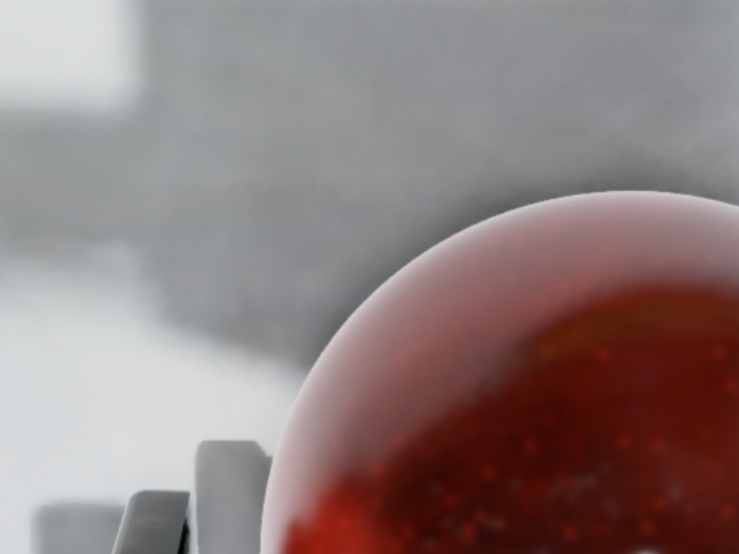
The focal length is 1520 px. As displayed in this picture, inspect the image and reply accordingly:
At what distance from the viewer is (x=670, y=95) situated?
0.18 m

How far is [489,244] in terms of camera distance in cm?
14.6

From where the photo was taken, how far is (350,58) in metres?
0.17

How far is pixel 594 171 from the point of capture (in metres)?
0.18

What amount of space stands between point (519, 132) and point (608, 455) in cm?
6.3

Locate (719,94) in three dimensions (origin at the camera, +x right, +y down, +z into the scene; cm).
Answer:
(3.9, -2.0, 17.6)

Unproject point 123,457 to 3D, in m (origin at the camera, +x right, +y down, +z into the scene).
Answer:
(-0.030, 0.022, 0.186)

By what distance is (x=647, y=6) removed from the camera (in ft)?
0.57

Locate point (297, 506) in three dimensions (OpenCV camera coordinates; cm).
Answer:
(-0.7, 2.1, 13.9)

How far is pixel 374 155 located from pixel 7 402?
0.177 feet

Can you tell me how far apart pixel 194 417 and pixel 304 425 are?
41 millimetres

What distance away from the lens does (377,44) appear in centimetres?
17.3

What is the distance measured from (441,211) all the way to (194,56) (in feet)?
0.11

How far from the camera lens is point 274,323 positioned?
18.1 centimetres

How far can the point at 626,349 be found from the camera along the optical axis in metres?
0.13

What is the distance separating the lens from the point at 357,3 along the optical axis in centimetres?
17.1
